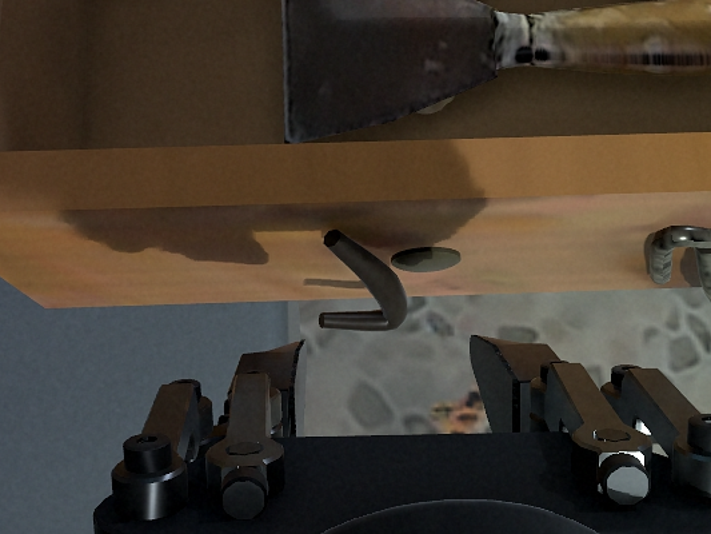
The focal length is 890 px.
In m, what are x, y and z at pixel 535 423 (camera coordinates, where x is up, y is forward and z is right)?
(-0.030, 0.171, 0.035)

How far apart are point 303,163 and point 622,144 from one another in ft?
0.27

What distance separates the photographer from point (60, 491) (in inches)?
23.84

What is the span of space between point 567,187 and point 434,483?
123mm

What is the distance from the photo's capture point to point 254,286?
12.08 inches

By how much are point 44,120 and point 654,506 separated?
228 mm

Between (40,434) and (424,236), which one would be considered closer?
(424,236)

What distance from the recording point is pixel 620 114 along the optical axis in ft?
1.08

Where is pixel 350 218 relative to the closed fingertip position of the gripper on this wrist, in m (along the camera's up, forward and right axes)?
(0.035, 0.003, -0.010)

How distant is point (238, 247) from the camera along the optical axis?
263mm

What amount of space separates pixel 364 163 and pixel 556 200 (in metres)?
0.05

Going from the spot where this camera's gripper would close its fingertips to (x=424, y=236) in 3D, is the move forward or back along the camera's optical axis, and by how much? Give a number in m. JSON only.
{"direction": "forward", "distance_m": 0.022}

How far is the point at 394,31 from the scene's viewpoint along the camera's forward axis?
32.2cm

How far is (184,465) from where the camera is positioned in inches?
4.78

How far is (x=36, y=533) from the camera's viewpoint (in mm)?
598

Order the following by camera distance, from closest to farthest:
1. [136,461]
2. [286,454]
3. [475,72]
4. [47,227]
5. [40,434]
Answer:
[136,461], [286,454], [47,227], [475,72], [40,434]

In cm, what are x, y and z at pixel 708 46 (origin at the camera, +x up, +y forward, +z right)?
(7.8, 31.4, 12.5)

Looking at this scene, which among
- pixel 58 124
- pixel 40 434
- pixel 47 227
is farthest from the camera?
pixel 40 434

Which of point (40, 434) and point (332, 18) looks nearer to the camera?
point (332, 18)

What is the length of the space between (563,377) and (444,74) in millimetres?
188

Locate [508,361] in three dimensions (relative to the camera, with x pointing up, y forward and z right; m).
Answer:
(-0.020, 0.191, 0.033)

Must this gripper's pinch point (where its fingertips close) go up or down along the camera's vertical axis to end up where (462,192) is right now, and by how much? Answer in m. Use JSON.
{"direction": "up", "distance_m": 0.041}

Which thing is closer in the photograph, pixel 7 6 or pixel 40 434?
pixel 7 6

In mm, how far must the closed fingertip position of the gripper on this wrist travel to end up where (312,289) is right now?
80

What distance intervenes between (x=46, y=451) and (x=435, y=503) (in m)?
0.57

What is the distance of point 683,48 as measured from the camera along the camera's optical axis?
12.38 inches

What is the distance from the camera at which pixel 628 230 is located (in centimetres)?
26.0
